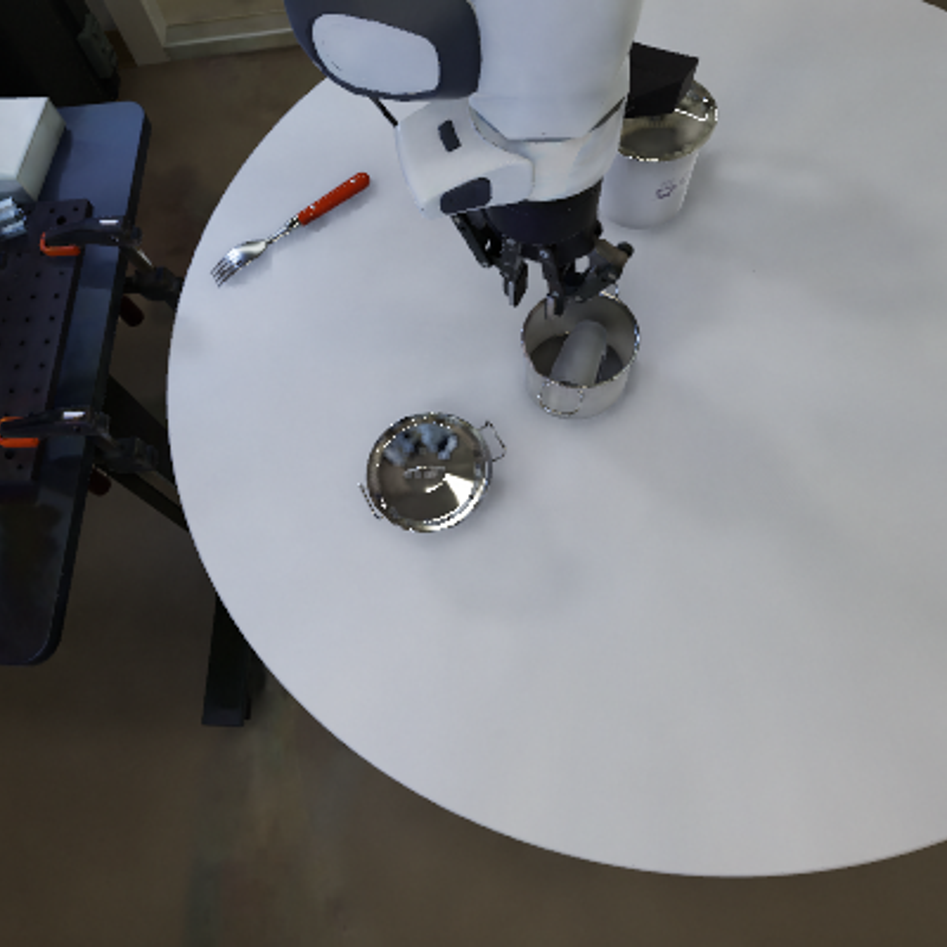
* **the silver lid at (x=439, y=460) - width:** 10 centimeters.
